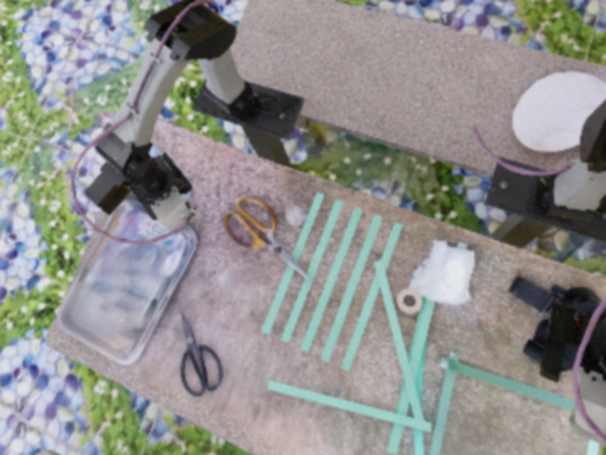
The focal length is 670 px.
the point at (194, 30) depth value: 98 cm
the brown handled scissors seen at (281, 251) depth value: 134 cm
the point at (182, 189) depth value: 125 cm
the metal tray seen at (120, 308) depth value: 136 cm
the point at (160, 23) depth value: 98 cm
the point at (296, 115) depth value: 140 cm
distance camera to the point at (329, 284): 134 cm
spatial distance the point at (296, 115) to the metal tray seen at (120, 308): 54 cm
